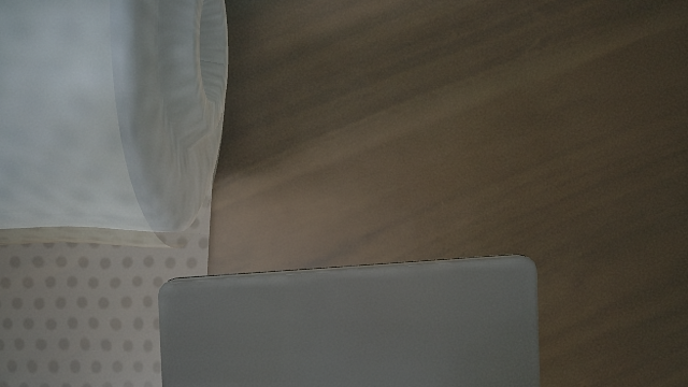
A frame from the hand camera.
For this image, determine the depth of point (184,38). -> 152 mm
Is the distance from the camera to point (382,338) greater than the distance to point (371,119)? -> no
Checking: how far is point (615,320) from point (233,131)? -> 179 mm
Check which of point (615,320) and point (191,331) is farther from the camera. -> point (615,320)
